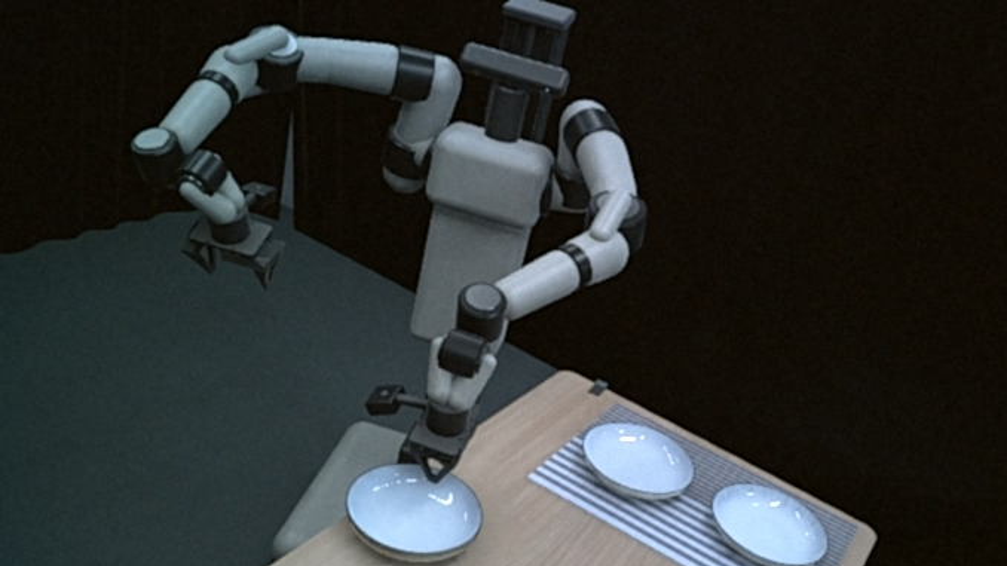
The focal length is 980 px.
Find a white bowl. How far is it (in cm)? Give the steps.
Pixel: (764, 535)
Opposite edges: (713, 499), (825, 555)
Span in the image = √((825 − 713)² + (555 − 499)²) = 125 px
Physical span ≈ 18.0 cm
Distance = focal length × physical span ÷ span in the image = 980 × 18.0 ÷ 125 = 141.1 cm
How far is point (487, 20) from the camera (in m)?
2.70
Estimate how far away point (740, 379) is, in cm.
272.5
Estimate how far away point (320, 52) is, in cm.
155.9
